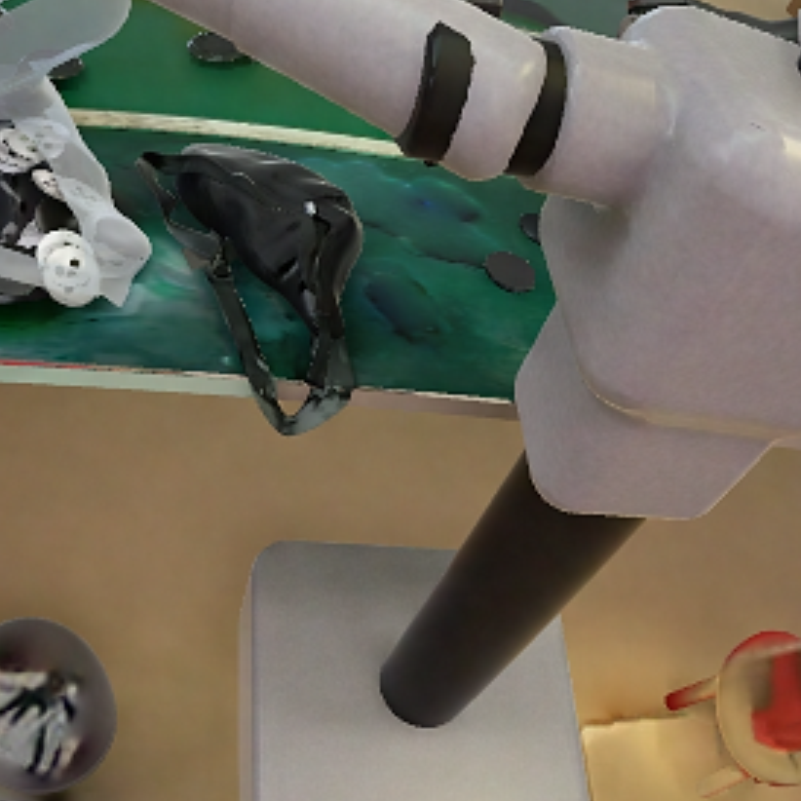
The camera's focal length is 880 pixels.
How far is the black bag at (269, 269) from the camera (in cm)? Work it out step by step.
Physical span ≈ 17.4 cm
Edge pixels: (216, 297), (361, 222)
Span in pixels = √((361 - 216)² + (297 - 222)²) = 163 px
Depth = focal length × physical span / span in pixels = 880 × 17.4 / 163 = 93.9 cm
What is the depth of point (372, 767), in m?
1.13
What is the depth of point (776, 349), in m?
0.48
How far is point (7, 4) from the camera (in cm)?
115.2
